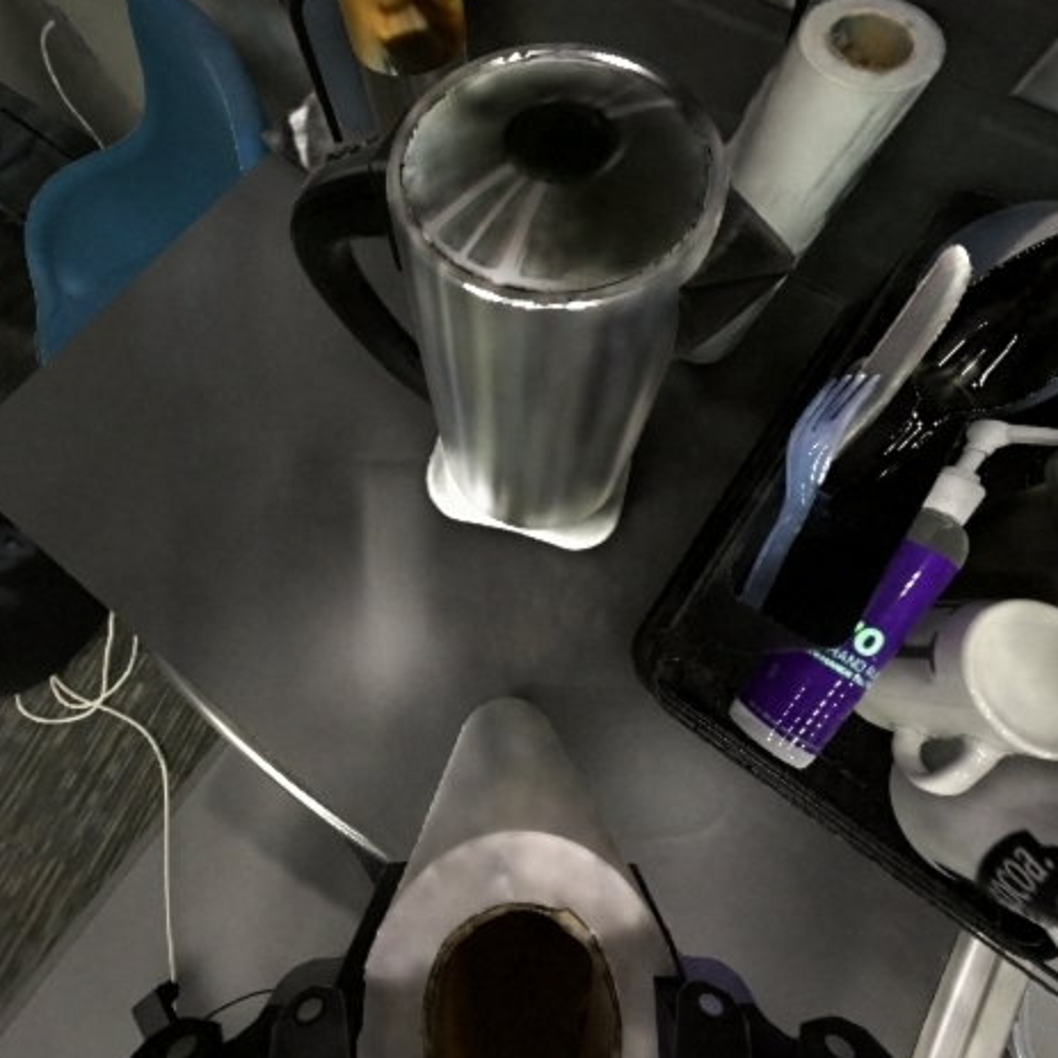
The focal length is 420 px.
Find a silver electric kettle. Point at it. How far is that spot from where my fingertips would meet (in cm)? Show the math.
Where the fingertips would meet: pixel (512, 888), depth ≈ 12.3 cm
Silver electric kettle: pixel (526, 275), depth ≈ 13.5 cm
Forward = object depth - fingertip depth = 13.5 - 12.3 = 1.2 cm
Right of the fingertips ≈ 0.4 cm
Down from the fingertips ≈ -18.6 cm
Straight-line distance = √(forward² + right² + down²) = √(1.2² + 0.4² + (-18.6)²) = 18.6 cm
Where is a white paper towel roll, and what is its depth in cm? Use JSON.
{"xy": [832, 129], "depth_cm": 21.3}
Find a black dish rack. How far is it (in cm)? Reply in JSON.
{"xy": [986, 204], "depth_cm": 28.0}
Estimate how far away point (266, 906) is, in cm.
104.0
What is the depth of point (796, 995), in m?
0.280
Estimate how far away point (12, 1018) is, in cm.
99.5
